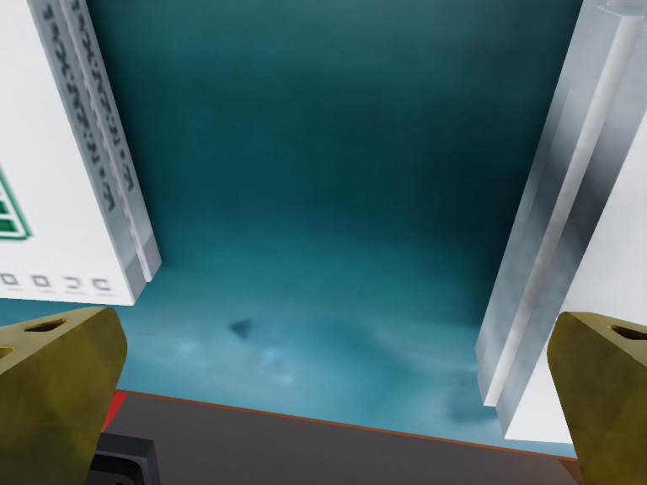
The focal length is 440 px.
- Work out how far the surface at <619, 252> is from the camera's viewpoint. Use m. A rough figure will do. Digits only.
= 0.10
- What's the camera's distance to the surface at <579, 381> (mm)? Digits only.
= 84
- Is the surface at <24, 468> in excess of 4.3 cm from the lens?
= yep
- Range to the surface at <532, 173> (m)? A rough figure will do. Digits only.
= 0.13
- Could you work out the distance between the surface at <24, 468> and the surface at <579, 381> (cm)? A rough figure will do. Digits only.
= 10
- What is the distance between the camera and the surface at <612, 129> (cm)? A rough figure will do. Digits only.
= 9
